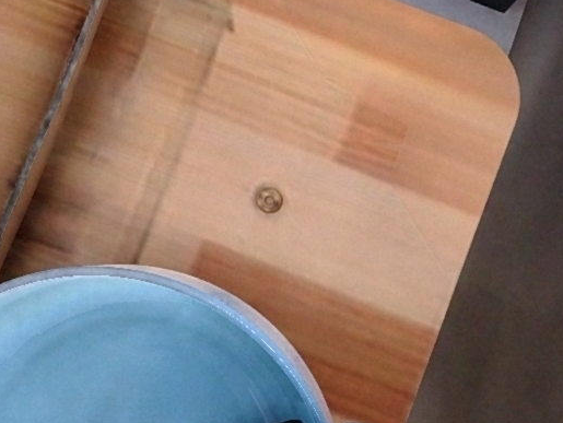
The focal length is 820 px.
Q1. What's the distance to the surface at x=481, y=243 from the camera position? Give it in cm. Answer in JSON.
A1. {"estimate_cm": 58.0}

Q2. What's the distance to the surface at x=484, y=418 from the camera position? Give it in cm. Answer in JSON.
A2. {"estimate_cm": 43.2}

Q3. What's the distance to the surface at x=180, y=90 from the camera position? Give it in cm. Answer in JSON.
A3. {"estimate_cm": 21.3}

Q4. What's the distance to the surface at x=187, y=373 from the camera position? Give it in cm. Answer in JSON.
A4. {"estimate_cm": 14.6}

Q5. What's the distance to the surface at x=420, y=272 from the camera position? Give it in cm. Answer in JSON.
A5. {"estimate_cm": 21.0}

